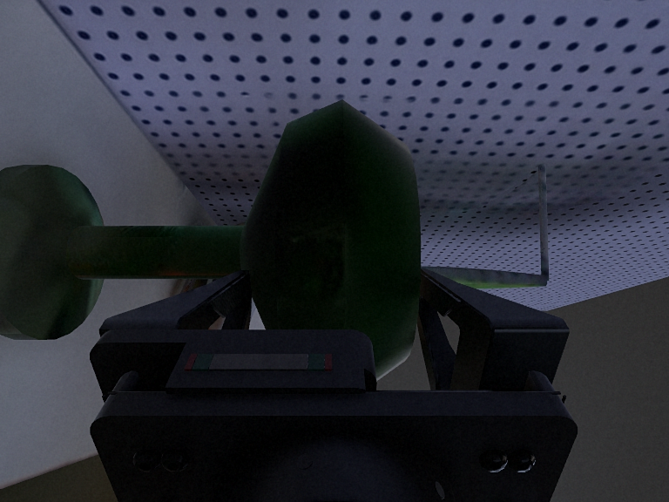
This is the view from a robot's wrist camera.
Input: Depth to the spot at pixel (368,396), please. Use a full sentence.
Output: Measured from the camera, the spot at pixel (368,396) is 87mm away.
Input: What is the distance between the camera and the spot at pixel (307,422)? Use a full sentence.
Output: In this image, the depth of the spot at pixel (307,422) is roughly 84mm.
Input: Give me the direct distance from the spot at pixel (368,396) to the spot at pixel (251,423). Use a full sentence.
Output: A straight line from the spot at pixel (368,396) to the spot at pixel (251,423) would be 25mm long.
Input: Can you tell how much farther the camera is from the spot at pixel (3,279) than from the spot at pixel (364,283)? Use a full sentence.
Output: Depth-wise, the spot at pixel (3,279) exceeds the spot at pixel (364,283) by 32mm.
Input: depth from camera for the spot at pixel (145,494)
Use a full sentence.
Output: The distance between the lens and the spot at pixel (145,494) is 95mm.
Input: does the camera sit more than 50mm from the spot at pixel (219,445)
(yes/no)
Output: Yes.
Input: What's the distance to the spot at pixel (251,423) from the camera position? Use a full sentence.
Output: The z-distance from the camera to the spot at pixel (251,423) is 84mm.
Input: how far is it the spot at pixel (219,445) to the spot at pixel (3,279)
Use a full sentence.
Output: A straight line from the spot at pixel (219,445) to the spot at pixel (3,279) would be 150mm long.
